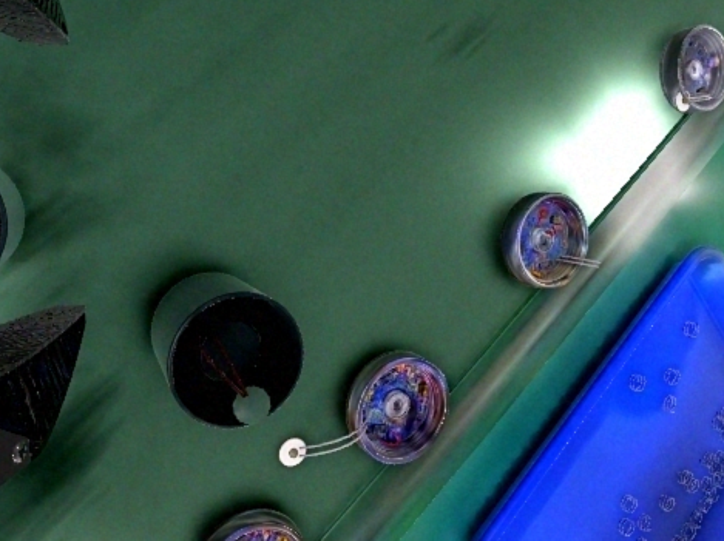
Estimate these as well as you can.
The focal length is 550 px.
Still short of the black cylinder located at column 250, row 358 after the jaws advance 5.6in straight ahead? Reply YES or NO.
NO

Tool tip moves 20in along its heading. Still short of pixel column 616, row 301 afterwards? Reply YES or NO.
NO

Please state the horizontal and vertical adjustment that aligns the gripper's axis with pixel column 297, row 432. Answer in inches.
2.3in to the right / 6.1in down

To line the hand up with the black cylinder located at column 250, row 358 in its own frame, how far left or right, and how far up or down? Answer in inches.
1.7in to the right / 3.4in down

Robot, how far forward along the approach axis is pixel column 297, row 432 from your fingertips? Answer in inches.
roughly 5.4in

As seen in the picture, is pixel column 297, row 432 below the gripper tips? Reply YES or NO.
YES

